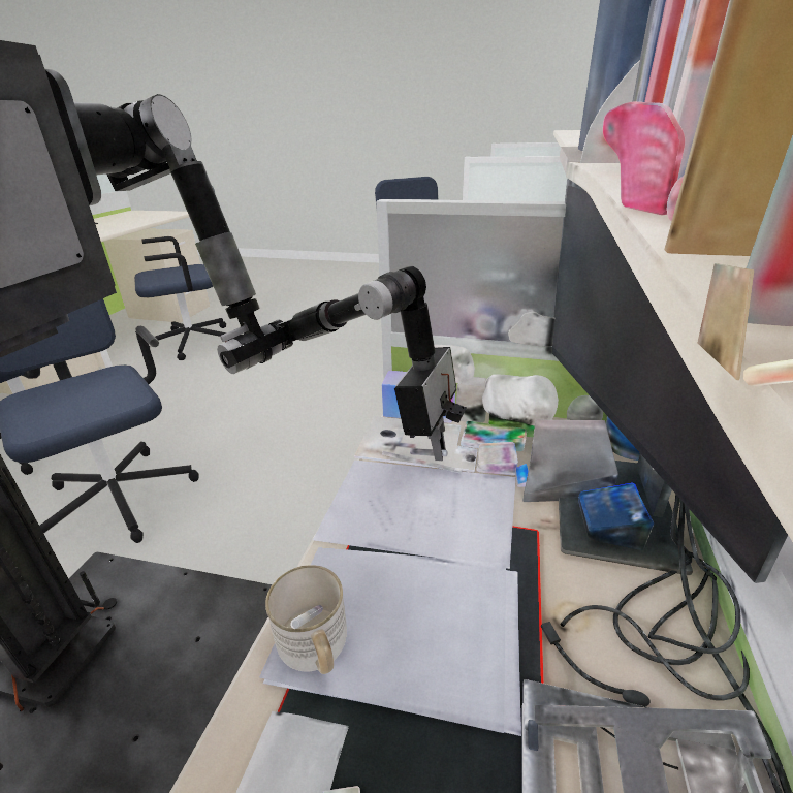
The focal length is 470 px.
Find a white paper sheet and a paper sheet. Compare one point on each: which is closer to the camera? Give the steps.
White paper sheet: pixel (455, 649), depth ~ 56.7 cm
Paper sheet: pixel (400, 519), depth ~ 75.6 cm
Comparison: 56.7 < 75.6
Answer: white paper sheet
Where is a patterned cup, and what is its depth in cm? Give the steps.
Position in the image: (320, 653)
Edge pixels: (270, 624), (345, 616)
Span in the image = sqrt((345 - 270)**2 + (624 - 616)**2) = 75 px
Real span ~ 8.5 cm
Distance = focal length * real span / span in the image = 470 * 8.5 / 75 = 53.3 cm
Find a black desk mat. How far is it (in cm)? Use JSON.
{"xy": [385, 760], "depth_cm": 47.2}
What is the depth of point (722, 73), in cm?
22.1
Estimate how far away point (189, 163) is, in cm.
77.3
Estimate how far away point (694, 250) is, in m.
0.261
